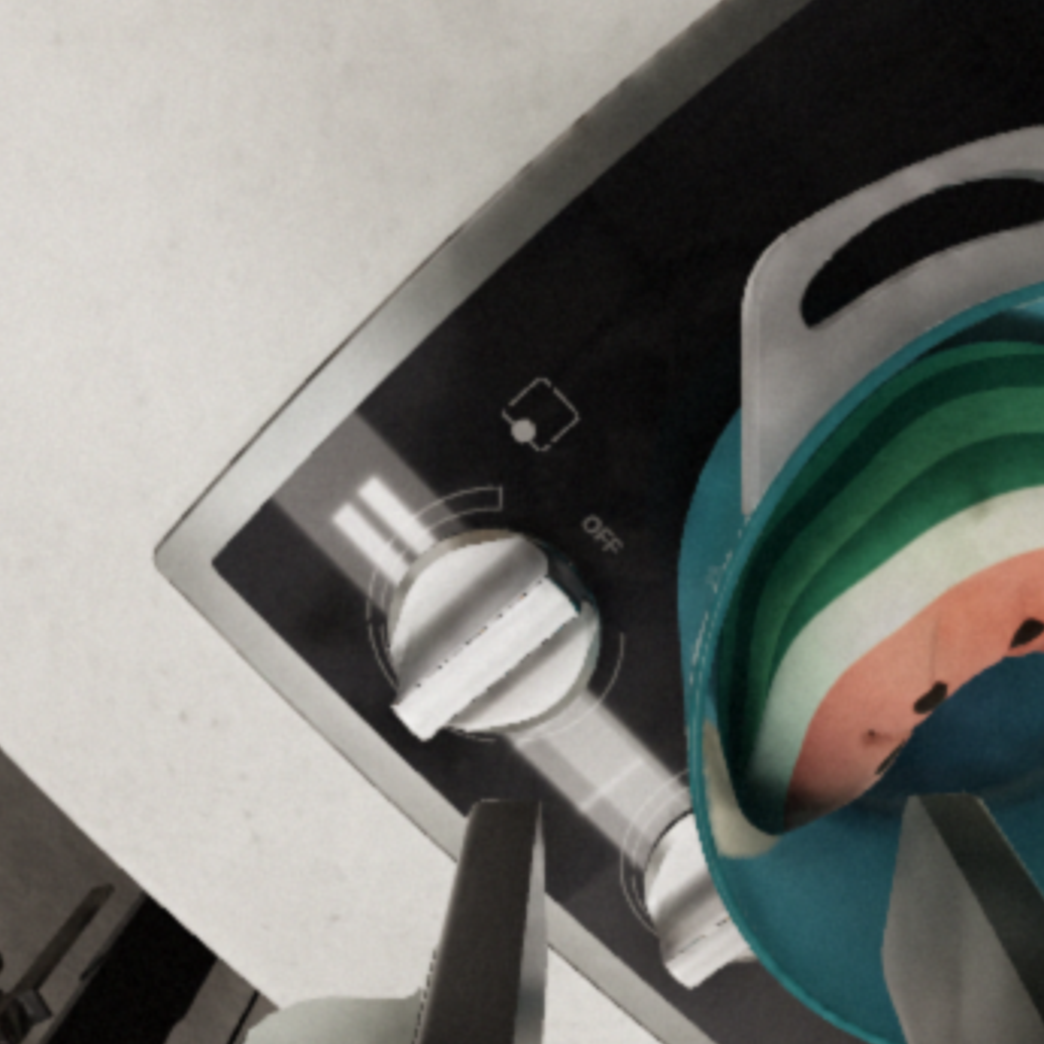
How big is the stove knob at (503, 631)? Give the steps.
True span ~ 4.1 cm
Edge pixels: (388, 636), (598, 627)
Apparent span = sqrt((598 - 388)**2 + (636 - 627)**2) = 210 px
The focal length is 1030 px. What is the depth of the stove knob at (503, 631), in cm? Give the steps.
Distance from the camera = focal length * true span / apparent span = 1030 * 4.1 / 210 = 20.1 cm
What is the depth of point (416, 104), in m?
0.174
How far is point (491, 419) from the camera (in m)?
0.188
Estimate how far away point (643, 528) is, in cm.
19.5
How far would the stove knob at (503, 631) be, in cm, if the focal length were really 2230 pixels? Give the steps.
Distance from the camera = focal length * true span / apparent span = 2230 * 4.1 / 210 = 43.5 cm
